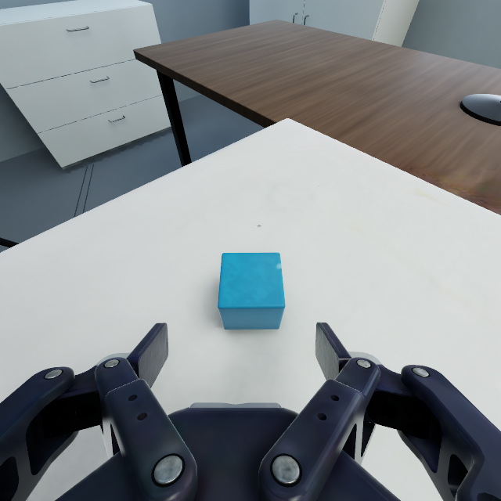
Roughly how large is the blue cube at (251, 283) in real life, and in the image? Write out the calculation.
Actual size ≈ 6.6 cm
Endpoints: (251, 253), (251, 329)
Size in the image = 329 - 253 = 76 px
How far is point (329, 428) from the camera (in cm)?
6.2
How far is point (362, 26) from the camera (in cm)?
130.1
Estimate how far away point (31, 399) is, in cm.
7.6
